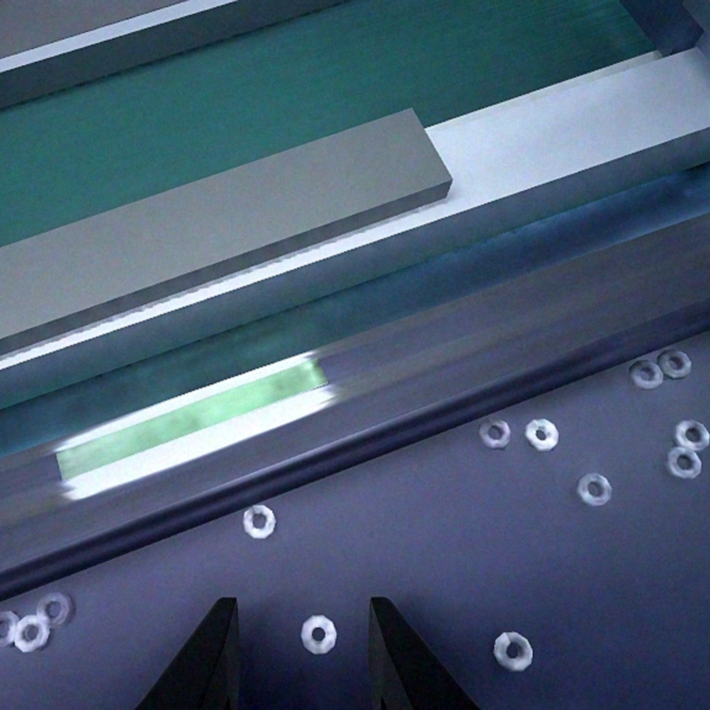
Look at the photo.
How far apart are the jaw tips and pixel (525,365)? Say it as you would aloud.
Sixty-four millimetres
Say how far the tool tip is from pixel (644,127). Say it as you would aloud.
One hundred twenty-five millimetres
